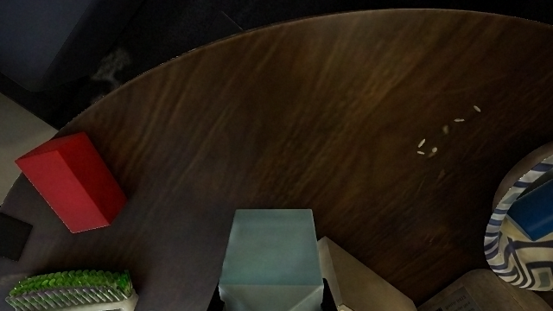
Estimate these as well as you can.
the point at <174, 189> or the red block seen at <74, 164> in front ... the red block seen at <74, 164>
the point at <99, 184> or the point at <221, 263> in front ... the point at <99, 184>
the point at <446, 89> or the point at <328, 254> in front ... the point at <446, 89>
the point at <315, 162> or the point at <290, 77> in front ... the point at <290, 77>
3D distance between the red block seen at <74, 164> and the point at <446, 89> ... 23.7 cm
